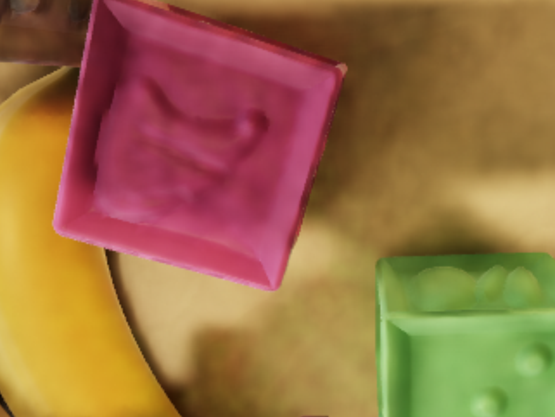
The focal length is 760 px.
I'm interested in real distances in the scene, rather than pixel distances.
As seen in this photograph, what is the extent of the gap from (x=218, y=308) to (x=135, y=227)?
6.4cm

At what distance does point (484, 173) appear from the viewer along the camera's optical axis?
222 millimetres

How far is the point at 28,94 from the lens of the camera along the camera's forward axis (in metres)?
0.213

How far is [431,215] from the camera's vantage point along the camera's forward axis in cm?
22.6

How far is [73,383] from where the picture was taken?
211 millimetres

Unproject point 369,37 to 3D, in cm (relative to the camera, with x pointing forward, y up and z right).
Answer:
(21.8, 4.7, 2.6)

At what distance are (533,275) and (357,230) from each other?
2.14 inches

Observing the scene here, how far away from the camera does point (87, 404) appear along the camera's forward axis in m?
0.212

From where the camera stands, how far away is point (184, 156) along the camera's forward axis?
0.582 feet

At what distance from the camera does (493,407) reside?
0.182m

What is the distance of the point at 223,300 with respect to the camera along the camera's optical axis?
23.9cm

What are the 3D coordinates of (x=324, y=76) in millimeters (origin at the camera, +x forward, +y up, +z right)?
(169, 28, 11)
